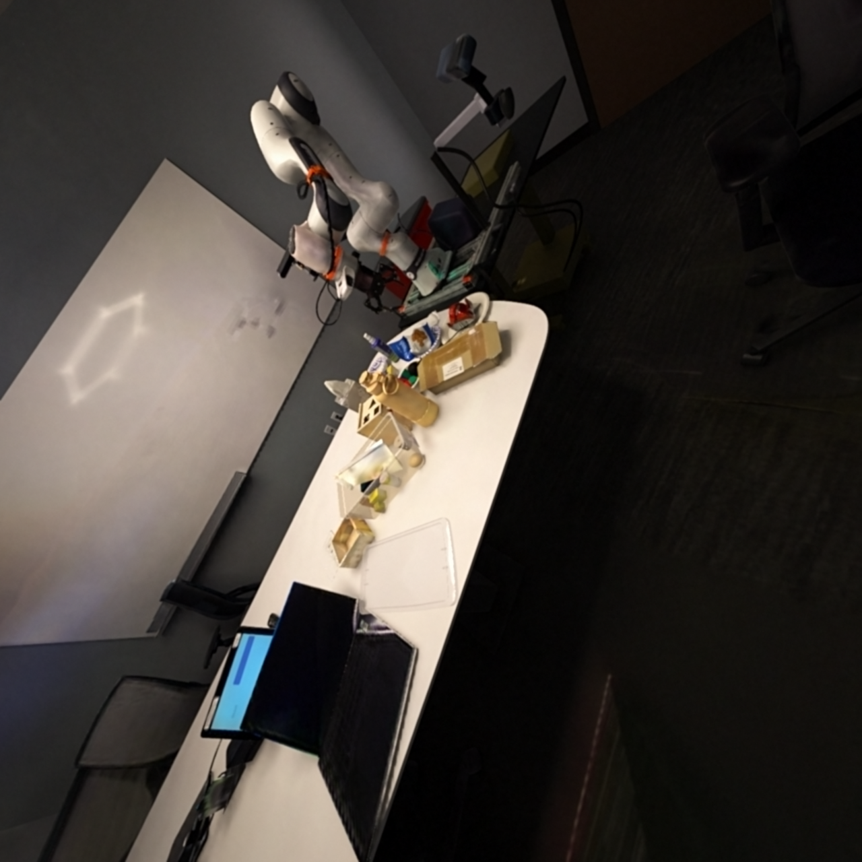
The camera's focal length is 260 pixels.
From the viewpoint of this photo, the clear plastic bin lid is 72.4 cm away.
Measured across, the long brown cardboard box at (466,348) comes to 13.6 cm.
